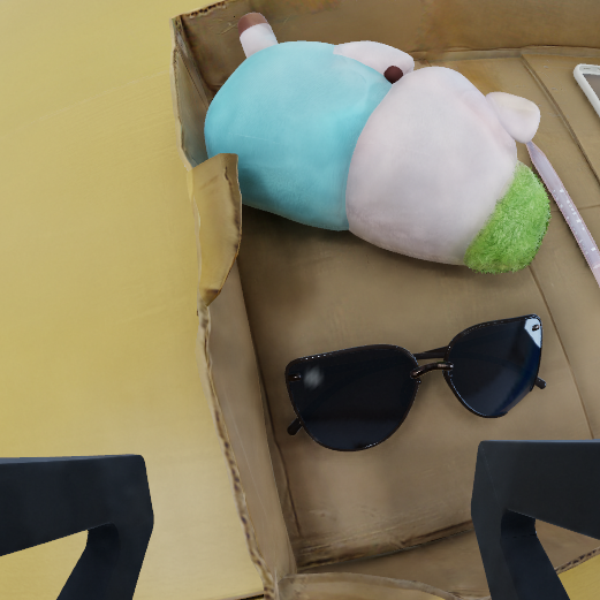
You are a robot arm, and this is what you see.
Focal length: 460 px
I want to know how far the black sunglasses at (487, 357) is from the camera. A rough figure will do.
0.22m.

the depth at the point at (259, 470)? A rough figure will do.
0.19m.

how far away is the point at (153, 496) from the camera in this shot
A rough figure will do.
0.23m.

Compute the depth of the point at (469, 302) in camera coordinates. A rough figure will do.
0.25m.

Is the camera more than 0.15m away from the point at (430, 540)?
Yep.

